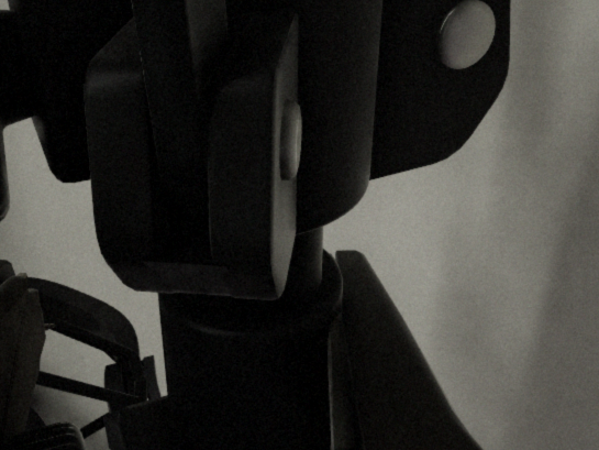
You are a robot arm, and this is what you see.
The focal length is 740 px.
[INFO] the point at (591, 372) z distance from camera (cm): 15
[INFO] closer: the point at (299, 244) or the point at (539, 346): point at (299, 244)
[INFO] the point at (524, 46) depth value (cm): 13
